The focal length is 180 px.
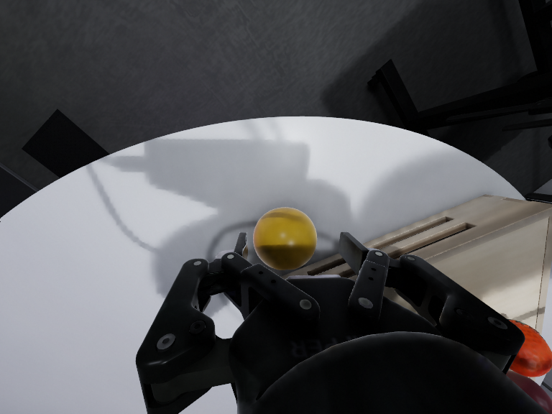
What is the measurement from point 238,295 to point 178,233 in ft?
0.36

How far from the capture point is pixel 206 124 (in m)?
0.82

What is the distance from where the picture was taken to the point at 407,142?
184 millimetres

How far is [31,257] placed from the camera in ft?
0.56

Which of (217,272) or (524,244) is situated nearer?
(217,272)

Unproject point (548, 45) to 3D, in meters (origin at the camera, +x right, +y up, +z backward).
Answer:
(1.230, 0.730, -0.793)

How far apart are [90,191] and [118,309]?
0.440ft

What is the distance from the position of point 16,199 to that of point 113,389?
1.02 m

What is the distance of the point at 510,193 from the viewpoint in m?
0.22

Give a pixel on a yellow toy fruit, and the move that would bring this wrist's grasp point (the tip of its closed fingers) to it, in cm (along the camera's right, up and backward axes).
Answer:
(285, 249), offset (-0.8, -0.7, 3.1)

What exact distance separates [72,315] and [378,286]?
0.999 ft

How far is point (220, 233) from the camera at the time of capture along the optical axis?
0.613 feet

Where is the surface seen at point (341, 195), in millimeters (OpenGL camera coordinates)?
(72, 13, -191)

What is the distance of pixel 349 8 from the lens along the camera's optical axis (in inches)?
30.06

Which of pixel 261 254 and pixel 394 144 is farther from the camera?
pixel 394 144

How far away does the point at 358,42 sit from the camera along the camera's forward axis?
31.53 inches

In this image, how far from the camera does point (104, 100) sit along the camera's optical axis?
2.464ft

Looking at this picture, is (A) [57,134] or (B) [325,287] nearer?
(B) [325,287]
